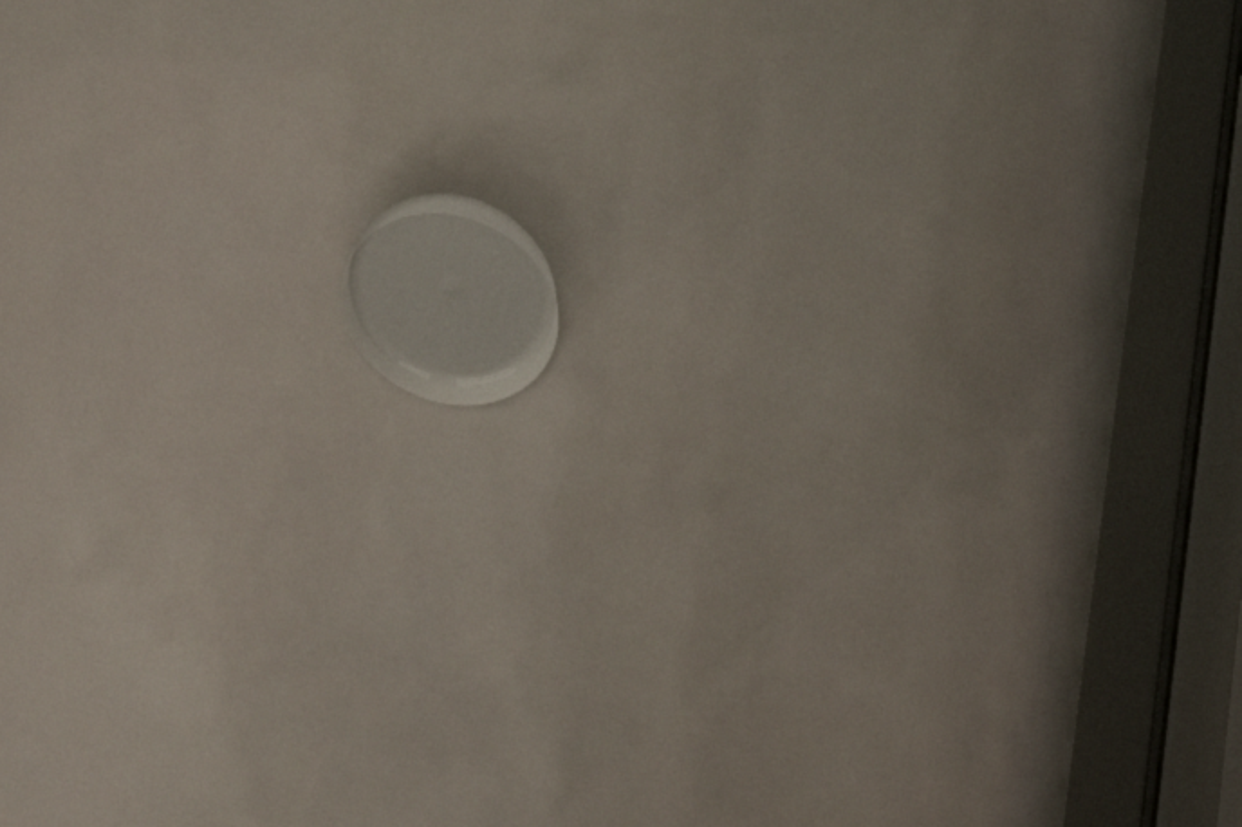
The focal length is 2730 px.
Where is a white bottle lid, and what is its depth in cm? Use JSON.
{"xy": [428, 302], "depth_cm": 35.3}
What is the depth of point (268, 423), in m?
0.355
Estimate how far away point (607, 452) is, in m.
0.358
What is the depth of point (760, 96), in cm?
37.6
